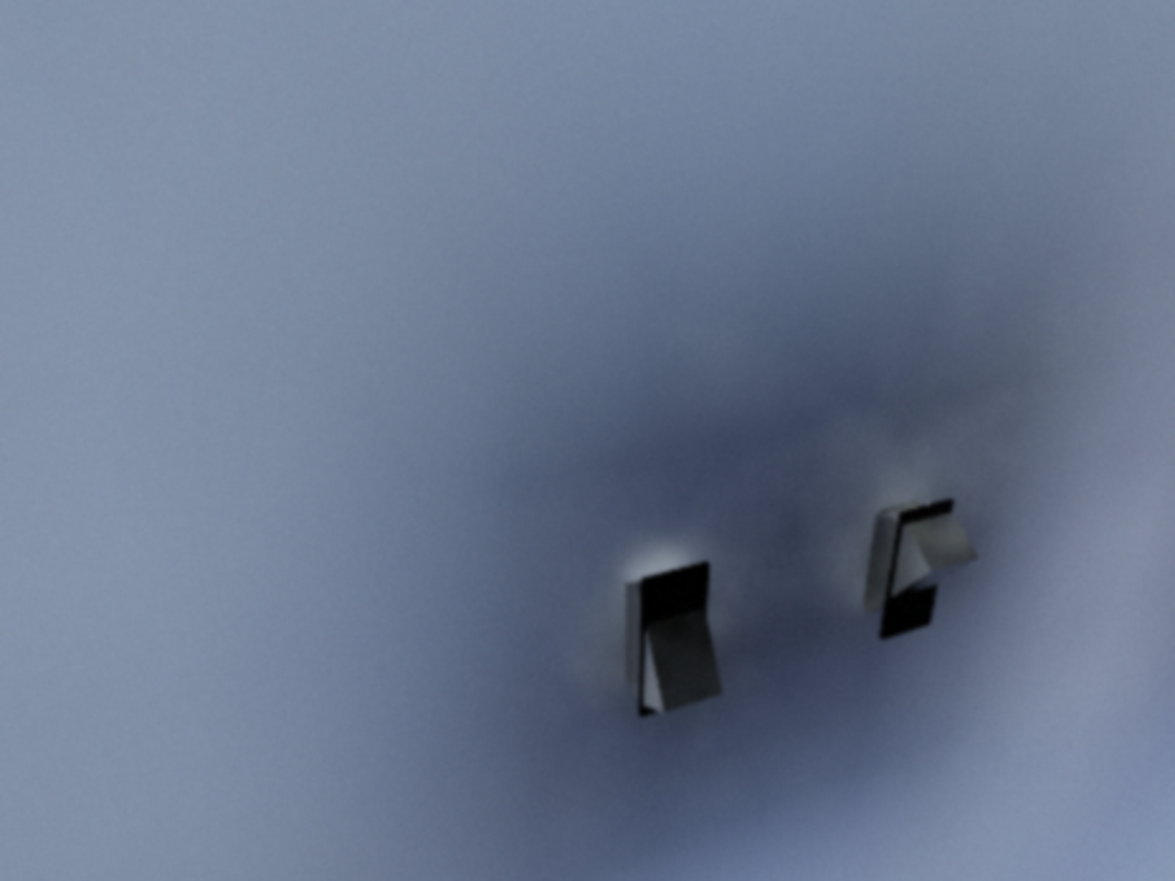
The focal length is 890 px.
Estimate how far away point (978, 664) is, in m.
0.176
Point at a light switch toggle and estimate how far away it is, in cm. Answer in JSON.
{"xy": [664, 682], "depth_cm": 12.6}
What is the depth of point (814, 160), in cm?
11.3
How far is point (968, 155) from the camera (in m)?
0.123
